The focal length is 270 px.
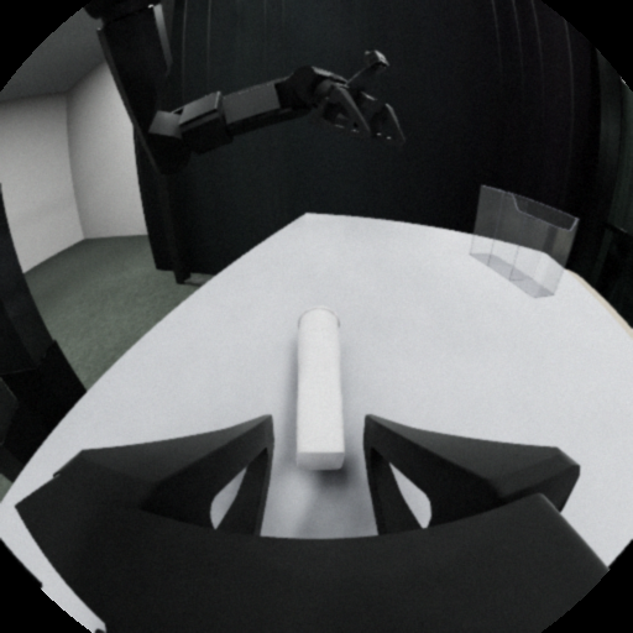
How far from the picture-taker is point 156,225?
1.528 m

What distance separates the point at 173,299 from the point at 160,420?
1.557 m

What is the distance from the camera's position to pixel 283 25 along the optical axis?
27.49 inches

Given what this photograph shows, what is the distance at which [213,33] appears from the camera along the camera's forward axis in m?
0.734

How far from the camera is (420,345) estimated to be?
6.47 inches

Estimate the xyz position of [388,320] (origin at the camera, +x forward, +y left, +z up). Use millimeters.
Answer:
(188, -52, -3)

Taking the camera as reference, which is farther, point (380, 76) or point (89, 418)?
point (380, 76)

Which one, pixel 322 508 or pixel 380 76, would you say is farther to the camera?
pixel 380 76

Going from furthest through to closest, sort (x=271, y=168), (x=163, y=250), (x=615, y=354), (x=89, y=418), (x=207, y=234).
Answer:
(x=163, y=250), (x=207, y=234), (x=271, y=168), (x=615, y=354), (x=89, y=418)

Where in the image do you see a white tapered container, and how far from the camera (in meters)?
(322, 340), 0.133 meters

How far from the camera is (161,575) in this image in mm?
14

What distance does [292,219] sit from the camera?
128.9 cm

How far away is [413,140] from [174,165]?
3.296ft

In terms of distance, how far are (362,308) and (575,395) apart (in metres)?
0.175

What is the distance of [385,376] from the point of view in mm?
142

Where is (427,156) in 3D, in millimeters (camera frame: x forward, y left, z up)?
(977, -495, 716)

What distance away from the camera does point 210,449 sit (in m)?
0.044

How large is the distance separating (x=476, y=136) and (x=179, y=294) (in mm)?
1813
